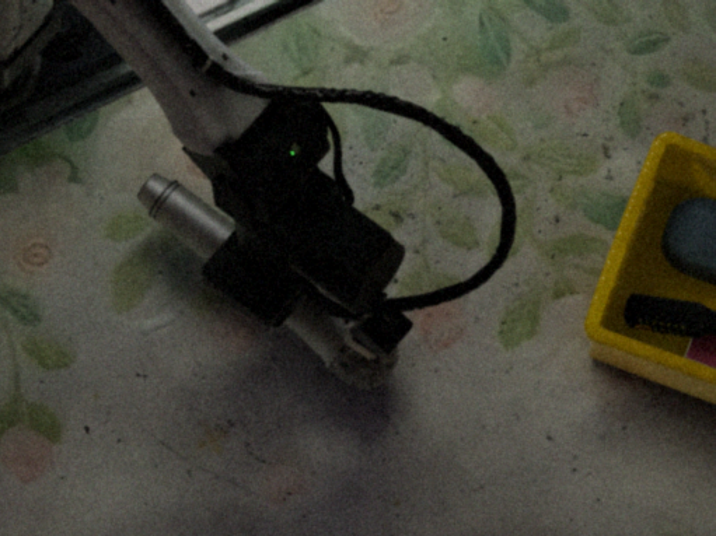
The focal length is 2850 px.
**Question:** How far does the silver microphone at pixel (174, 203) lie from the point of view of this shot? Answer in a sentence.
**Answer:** The camera sees the silver microphone at pixel (174, 203) at a depth of 2.16 m.

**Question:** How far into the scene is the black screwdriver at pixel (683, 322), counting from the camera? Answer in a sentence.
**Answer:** The distance from the camera to the black screwdriver at pixel (683, 322) comes out to 2.16 m.

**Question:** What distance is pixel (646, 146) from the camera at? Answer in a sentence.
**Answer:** The image puts pixel (646, 146) at a depth of 2.26 m.

